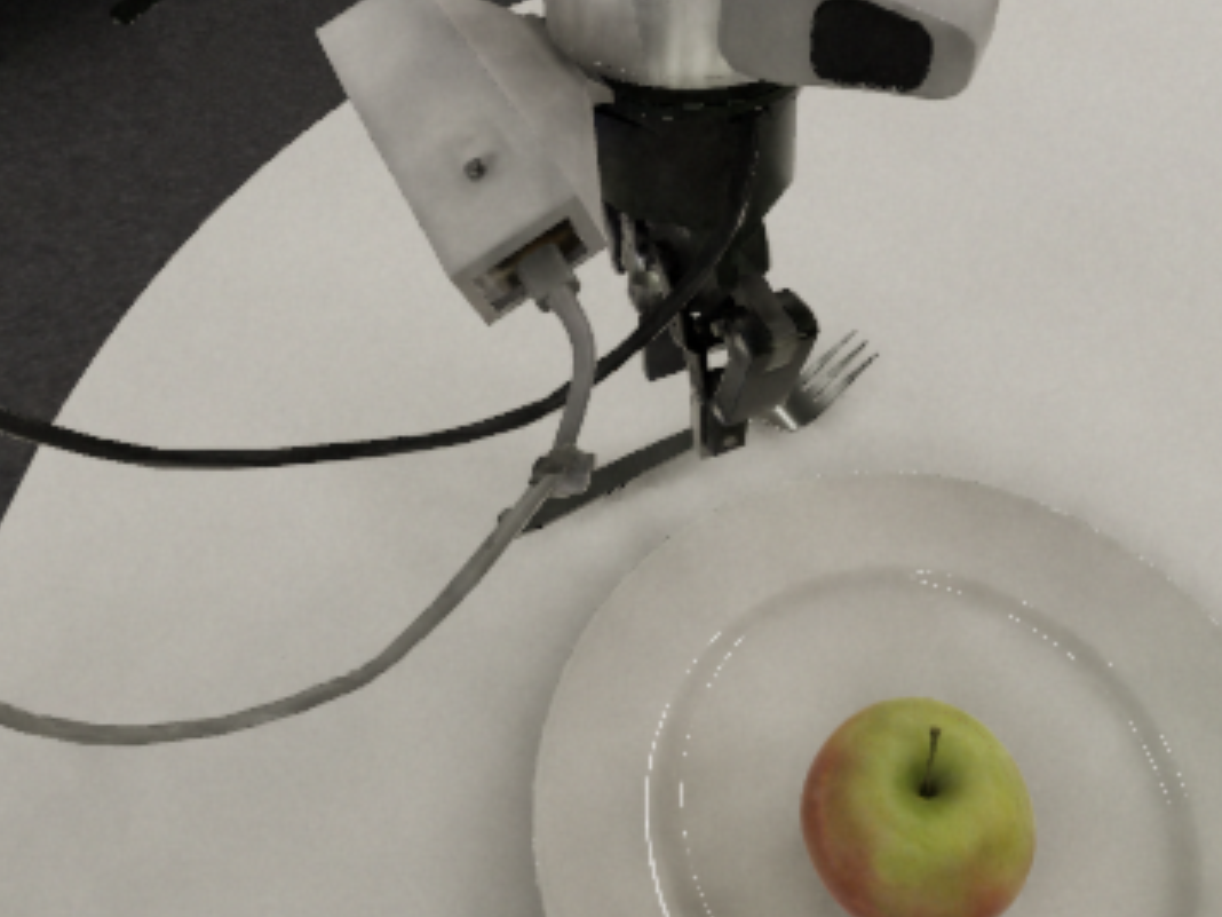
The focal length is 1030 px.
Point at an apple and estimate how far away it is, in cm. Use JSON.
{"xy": [890, 832], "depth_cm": 27.9}
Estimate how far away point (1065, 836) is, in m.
0.340
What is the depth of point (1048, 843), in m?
0.339
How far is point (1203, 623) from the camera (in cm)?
37.0
